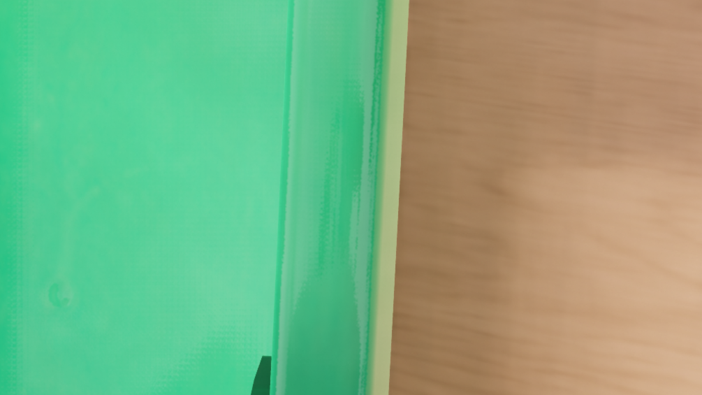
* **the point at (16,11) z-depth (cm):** 26.0
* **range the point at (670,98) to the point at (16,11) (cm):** 22.4
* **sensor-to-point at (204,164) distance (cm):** 23.8
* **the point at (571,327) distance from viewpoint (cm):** 23.5
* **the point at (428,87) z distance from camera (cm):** 24.6
